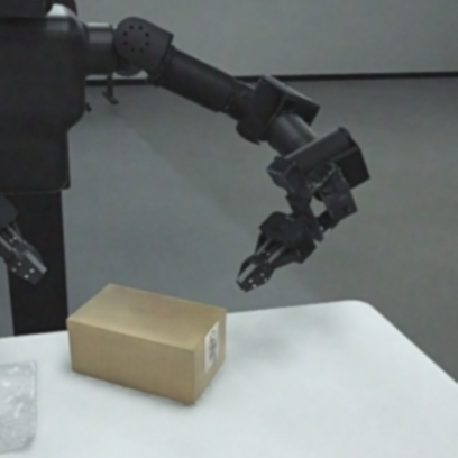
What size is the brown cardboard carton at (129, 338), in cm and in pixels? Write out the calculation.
Physical span ≈ 26.4 cm
Opposite edges: (67, 325), (224, 360)
Apparent span = sqrt((224 - 67)^2 + (360 - 325)^2) = 161 px
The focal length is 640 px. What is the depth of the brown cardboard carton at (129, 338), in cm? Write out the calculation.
Depth = focal length * physical span / apparent span = 640 * 26.4 / 161 = 104.9 cm
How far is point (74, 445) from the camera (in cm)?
91.3
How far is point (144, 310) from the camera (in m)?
1.050
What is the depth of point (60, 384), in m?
1.042
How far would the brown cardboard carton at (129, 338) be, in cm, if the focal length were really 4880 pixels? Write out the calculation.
Depth = focal length * physical span / apparent span = 4880 * 26.4 / 161 = 800.2 cm
